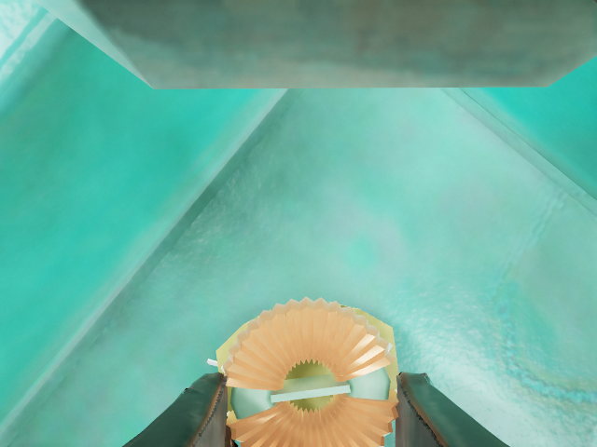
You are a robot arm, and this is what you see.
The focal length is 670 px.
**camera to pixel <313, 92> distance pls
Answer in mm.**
approximately 138 mm

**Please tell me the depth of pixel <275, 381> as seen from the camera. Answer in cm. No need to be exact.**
approximately 11 cm

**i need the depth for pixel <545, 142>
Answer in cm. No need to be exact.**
approximately 13 cm

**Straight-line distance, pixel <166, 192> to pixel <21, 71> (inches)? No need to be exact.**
approximately 2 in

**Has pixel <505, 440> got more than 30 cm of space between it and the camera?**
no

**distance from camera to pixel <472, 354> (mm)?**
approximately 135 mm

